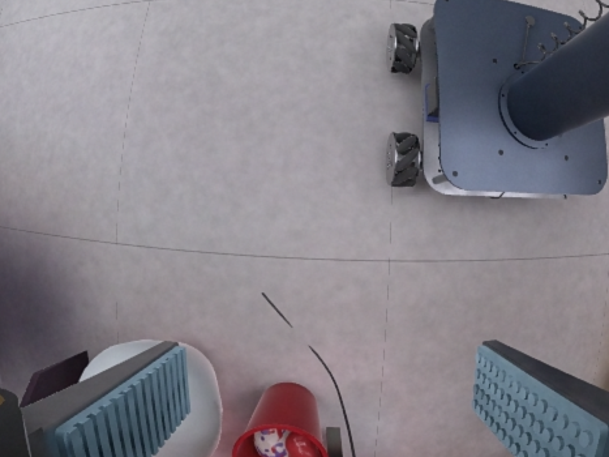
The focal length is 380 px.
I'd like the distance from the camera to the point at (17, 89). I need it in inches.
41.4 in
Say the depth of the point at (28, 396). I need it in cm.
74.5 cm
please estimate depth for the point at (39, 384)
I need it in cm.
79.3 cm
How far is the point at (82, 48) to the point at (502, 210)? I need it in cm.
146.6 cm
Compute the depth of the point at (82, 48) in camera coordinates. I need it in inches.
40.9 in
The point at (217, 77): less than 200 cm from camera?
yes
